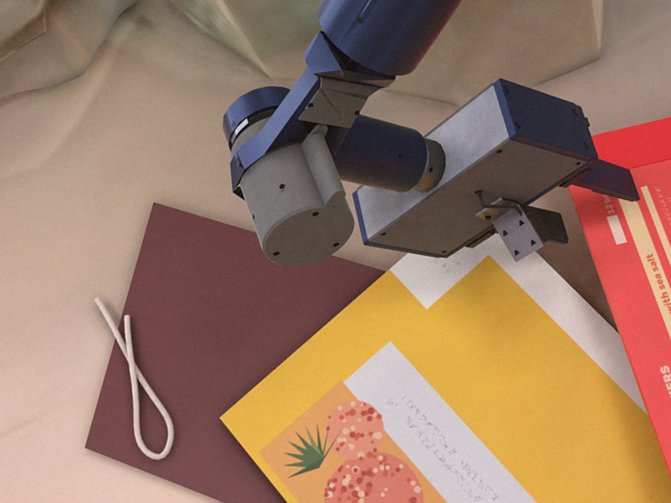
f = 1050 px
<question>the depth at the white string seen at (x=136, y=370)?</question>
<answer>About 93.1 cm from the camera.</answer>
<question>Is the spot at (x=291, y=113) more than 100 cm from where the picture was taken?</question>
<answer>no</answer>
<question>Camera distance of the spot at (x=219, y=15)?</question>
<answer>The camera is 96.8 cm from the spot at (x=219, y=15).</answer>
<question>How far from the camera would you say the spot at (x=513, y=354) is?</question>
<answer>I'd estimate 85.3 cm.</answer>
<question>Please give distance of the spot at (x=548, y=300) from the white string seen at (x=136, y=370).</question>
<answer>Approximately 36.4 cm.</answer>
